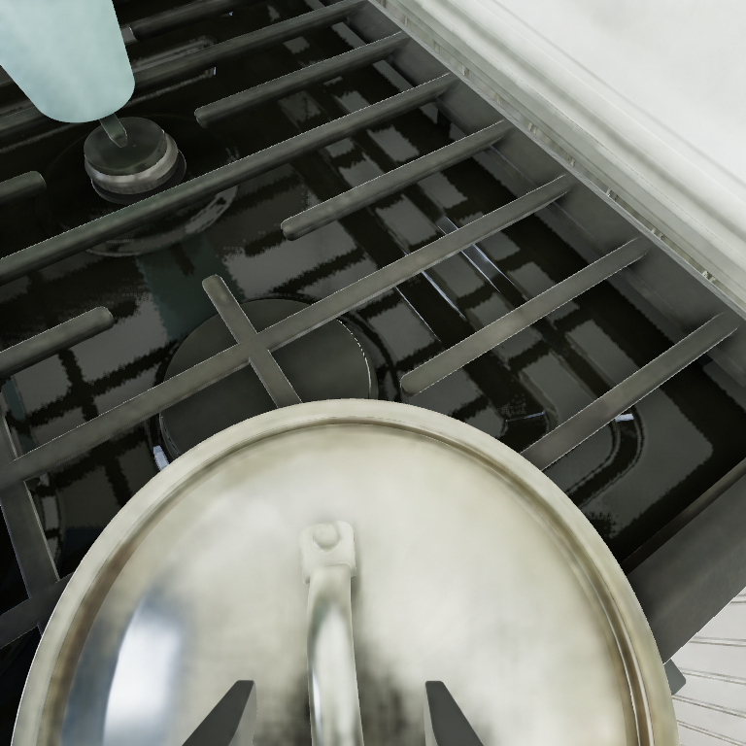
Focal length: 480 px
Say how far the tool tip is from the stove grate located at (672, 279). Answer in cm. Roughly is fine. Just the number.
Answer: 22
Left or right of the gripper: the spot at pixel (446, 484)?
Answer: right
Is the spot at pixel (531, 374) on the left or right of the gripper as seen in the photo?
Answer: right
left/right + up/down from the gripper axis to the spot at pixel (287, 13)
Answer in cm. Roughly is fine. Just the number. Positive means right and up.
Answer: -6, 29
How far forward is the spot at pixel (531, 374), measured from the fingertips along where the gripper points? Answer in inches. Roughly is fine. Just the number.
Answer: 6
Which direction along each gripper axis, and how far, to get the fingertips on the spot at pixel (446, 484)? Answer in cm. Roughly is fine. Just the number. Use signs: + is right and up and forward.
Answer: 3, 2, 7
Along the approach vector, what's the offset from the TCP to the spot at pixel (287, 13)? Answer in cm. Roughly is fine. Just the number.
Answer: 33
